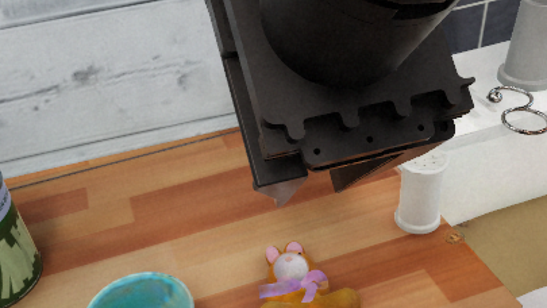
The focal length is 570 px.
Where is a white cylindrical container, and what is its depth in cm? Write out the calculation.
Pixel: (419, 203)
Edges: (401, 186), (440, 193)
Span in the image = √((440 − 401)² + (193 − 186)²) = 40 px
Physical span ≈ 2.4 cm
Distance = focal length × physical span ÷ span in the image = 570 × 2.4 ÷ 40 = 34.2 cm
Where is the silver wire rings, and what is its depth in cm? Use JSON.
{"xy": [493, 97], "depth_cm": 47.6}
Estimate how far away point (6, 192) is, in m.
0.345
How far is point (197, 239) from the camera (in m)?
0.392
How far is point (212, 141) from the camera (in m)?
0.484
